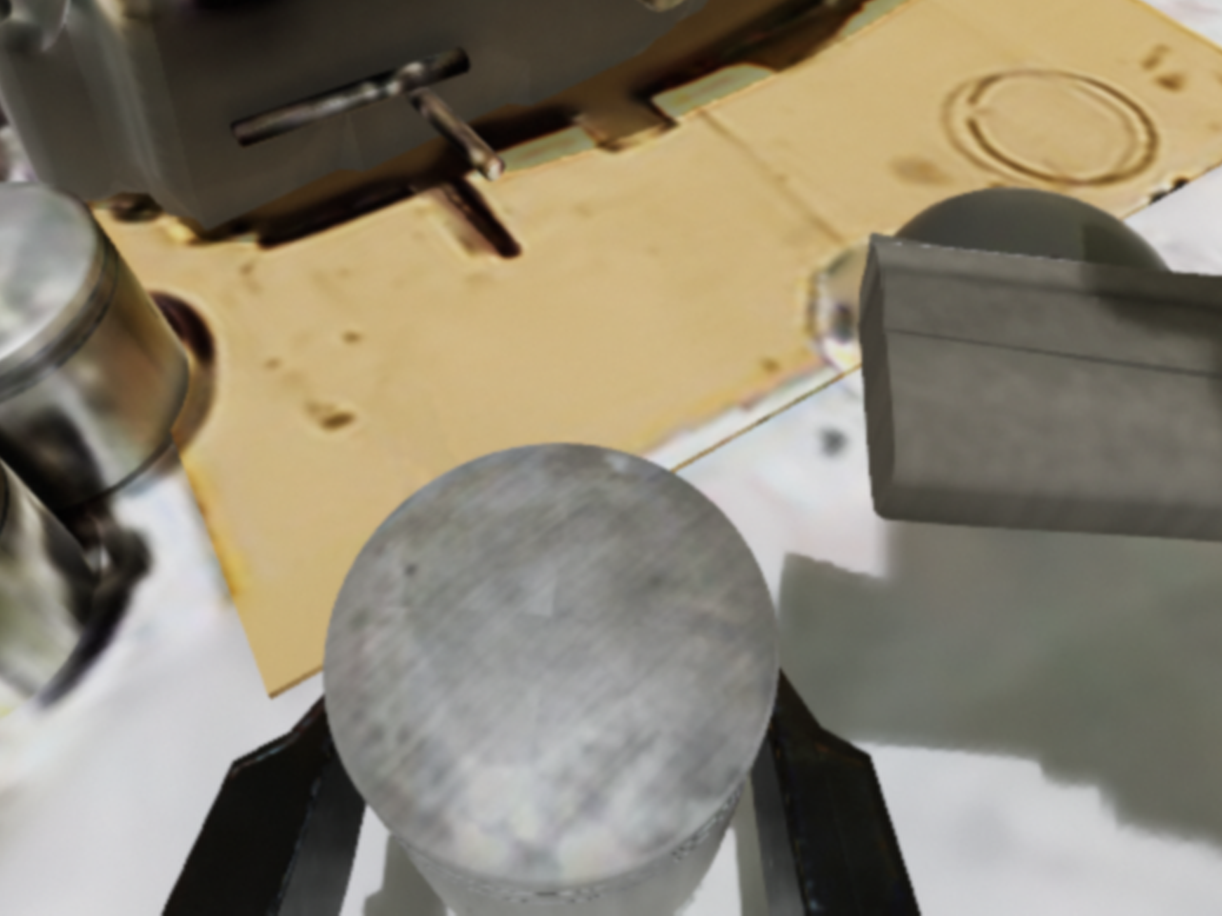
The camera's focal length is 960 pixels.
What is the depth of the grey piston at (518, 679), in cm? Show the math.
Real size ≈ 5.2 cm
Opposite edges: (322, 679), (778, 679)
Size in the image = 778 − 322 = 456 px
Depth = focal length × real size ÷ size in the image = 960 × 5.2 ÷ 456 = 10.9 cm
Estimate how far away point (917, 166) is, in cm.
30.1
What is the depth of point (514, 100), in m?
0.32
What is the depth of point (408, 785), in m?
0.10
